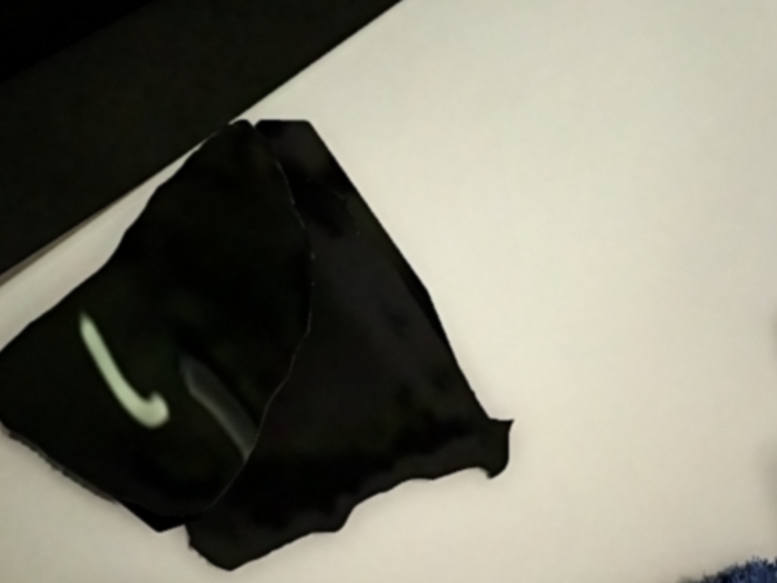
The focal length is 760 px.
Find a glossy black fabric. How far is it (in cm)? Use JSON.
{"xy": [109, 372], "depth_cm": 22.7}
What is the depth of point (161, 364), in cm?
22.8
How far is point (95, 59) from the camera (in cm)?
115.3
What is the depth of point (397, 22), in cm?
32.4
